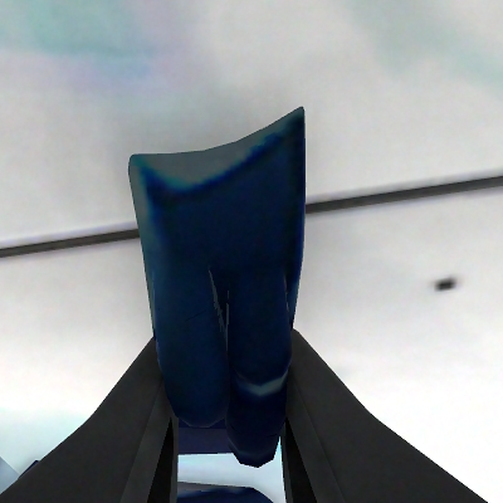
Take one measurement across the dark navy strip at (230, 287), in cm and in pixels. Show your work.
Physical size ≈ 2.2 cm
Opposite edges: (147, 287), (298, 287)
Apparent size = 298 − 147 = 151 px
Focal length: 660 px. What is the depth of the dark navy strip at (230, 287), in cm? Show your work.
Distance from the camera = focal length × physical size ÷ apparent size = 660 × 2.2 ÷ 151 = 9.6 cm
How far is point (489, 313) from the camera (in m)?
0.140
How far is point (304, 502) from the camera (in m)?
0.098
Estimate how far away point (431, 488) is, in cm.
6.3
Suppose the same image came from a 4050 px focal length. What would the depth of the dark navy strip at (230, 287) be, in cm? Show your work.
Distance from the camera = focal length × physical size ÷ apparent size = 4050 × 2.2 ÷ 151 = 59.0 cm
